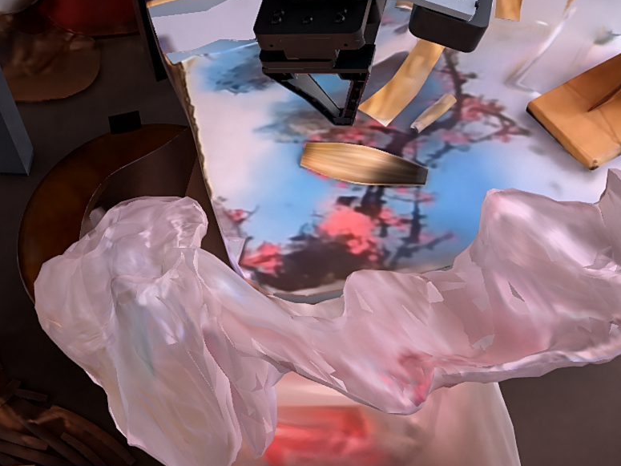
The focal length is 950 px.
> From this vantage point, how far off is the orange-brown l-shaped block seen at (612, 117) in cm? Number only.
70.5
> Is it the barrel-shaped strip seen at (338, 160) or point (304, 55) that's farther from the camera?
barrel-shaped strip seen at (338, 160)
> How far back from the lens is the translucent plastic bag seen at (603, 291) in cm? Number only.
62.4
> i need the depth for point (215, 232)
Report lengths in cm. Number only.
68.8
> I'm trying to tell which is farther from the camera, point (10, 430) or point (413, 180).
point (10, 430)
